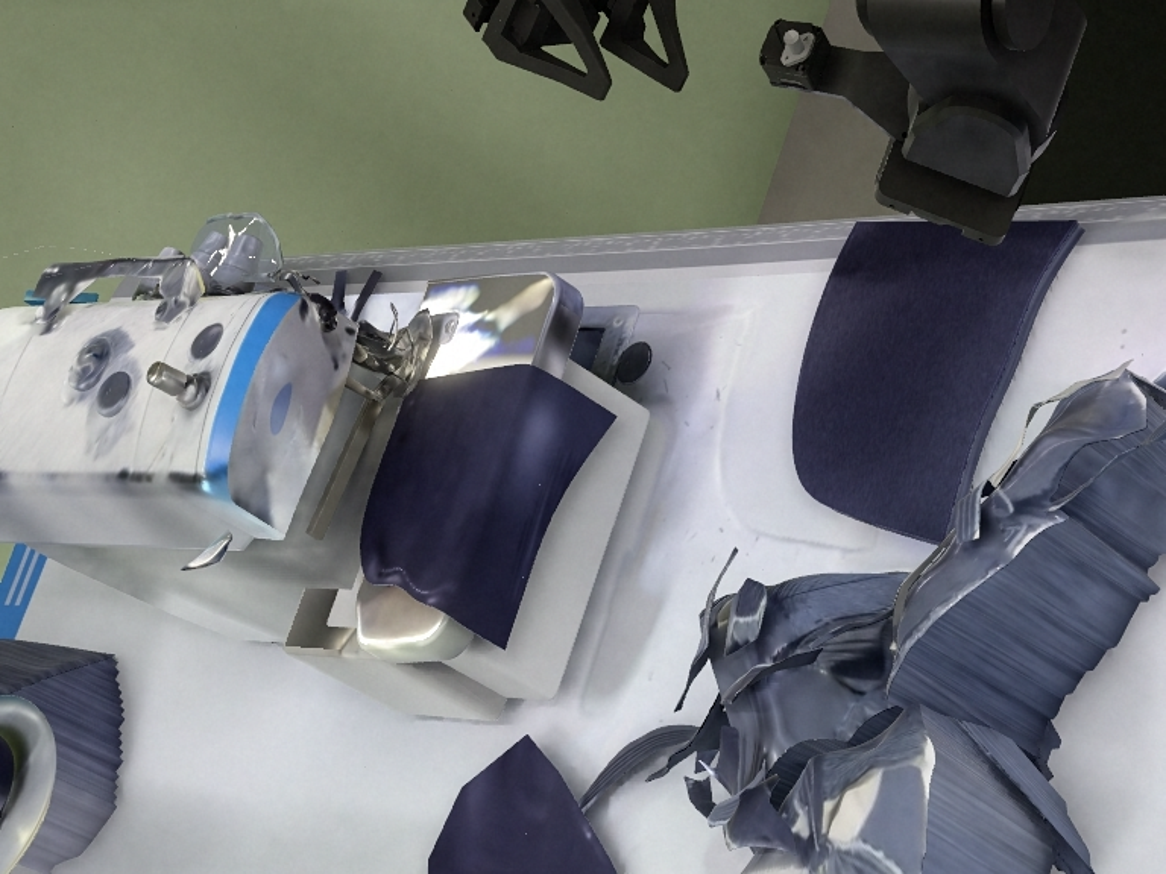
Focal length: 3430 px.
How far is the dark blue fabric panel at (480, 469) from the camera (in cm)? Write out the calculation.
Physical span ≈ 13.8 cm
Endpoints: (418, 600), (531, 364)
Apparent span = √((531 − 418)² + (600 − 364)²) = 262 px
Depth = focal length × physical span ÷ apparent span = 3430 × 13.8 ÷ 262 = 180.7 cm
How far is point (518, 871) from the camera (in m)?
1.786
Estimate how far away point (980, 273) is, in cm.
174.2
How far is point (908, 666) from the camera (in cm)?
152.6
